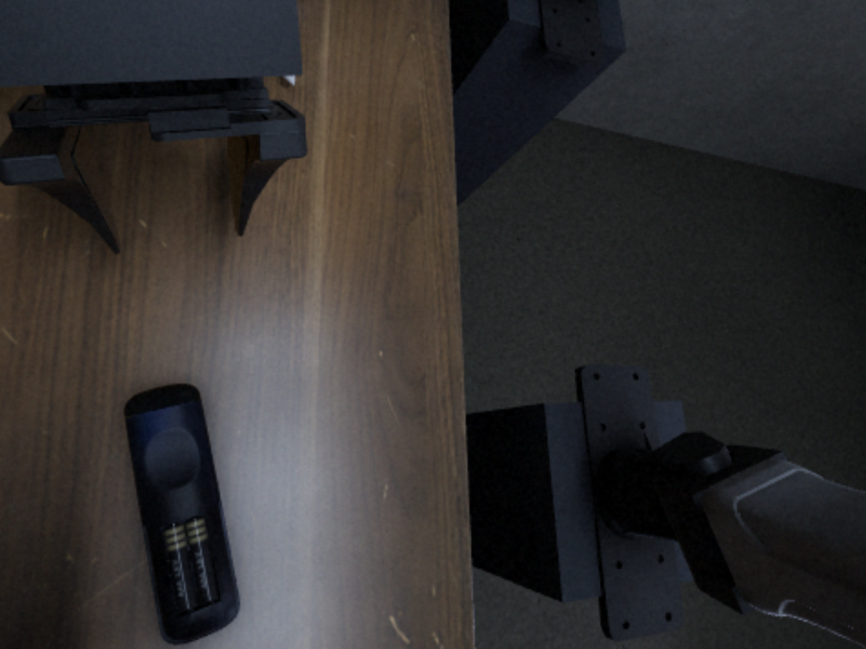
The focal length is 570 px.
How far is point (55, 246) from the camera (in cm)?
34.9
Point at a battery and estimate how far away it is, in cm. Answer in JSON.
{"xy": [175, 537], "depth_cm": 31.5}
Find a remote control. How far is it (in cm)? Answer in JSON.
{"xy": [173, 408], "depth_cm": 33.0}
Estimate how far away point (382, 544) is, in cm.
37.3
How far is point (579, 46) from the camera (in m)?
0.57
